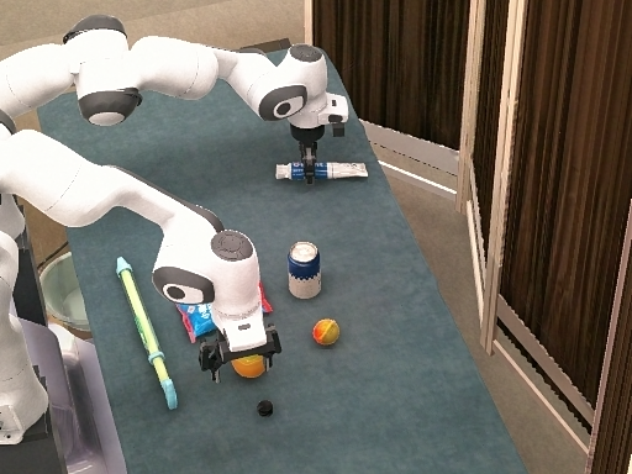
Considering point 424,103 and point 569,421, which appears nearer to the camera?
point 569,421

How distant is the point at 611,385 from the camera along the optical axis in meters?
2.513

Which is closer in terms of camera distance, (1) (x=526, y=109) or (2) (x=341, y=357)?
(2) (x=341, y=357)

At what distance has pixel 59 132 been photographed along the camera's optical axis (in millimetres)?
3603

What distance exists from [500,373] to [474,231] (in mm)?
510

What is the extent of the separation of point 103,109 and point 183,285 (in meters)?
0.517

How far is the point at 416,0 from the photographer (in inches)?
156.74

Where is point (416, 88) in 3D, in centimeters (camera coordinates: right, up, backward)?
(27.0, 39.9, -418.5)

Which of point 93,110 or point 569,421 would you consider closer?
point 93,110

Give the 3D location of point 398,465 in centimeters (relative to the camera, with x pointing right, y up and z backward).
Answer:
(15.4, -42.9, -292.4)

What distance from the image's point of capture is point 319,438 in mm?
2972

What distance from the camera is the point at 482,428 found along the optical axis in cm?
297.9

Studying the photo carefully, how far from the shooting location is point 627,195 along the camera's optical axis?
312.9cm

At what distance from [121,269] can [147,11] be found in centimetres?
199.3

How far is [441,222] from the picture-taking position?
14.322ft

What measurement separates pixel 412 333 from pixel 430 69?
1.157 metres

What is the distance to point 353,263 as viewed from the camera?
3.290 metres
